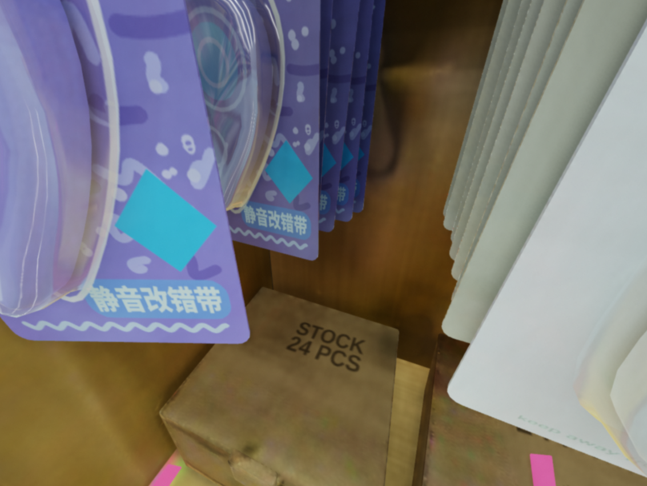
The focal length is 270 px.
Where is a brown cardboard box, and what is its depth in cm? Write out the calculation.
Position in the image: (278, 425)
Edge pixels: (186, 378), (388, 442)
Span in pixels = √((388 − 186)² + (442 − 378)²) = 212 px
Physical span ≈ 15.3 cm
Depth = focal length × physical span ÷ span in pixels = 270 × 15.3 ÷ 212 = 19.5 cm
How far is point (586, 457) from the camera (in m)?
0.167
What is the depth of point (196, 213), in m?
0.060
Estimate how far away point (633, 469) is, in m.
0.051
